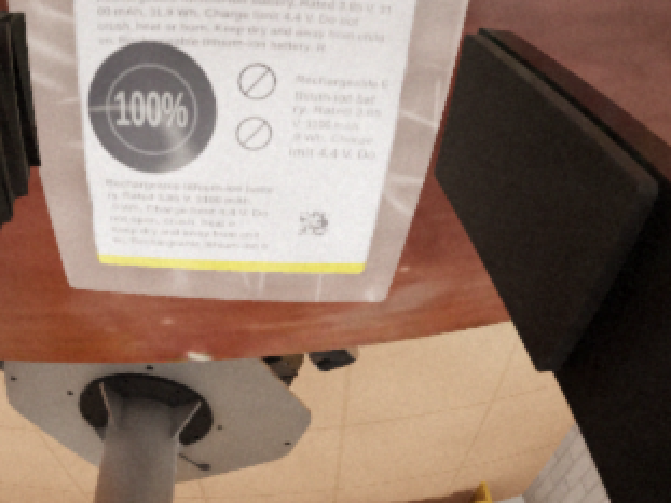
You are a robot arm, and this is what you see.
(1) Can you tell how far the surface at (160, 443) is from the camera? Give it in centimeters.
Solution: Roughly 79.1 centimeters from the viewpoint.
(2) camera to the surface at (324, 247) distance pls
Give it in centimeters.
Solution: Close to 12.2 centimeters.
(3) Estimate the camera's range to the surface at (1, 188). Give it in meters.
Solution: 0.062 meters or so.
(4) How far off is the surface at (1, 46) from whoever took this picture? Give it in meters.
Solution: 0.057 meters from the camera.
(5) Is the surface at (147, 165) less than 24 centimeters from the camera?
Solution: yes
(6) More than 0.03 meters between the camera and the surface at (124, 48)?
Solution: yes
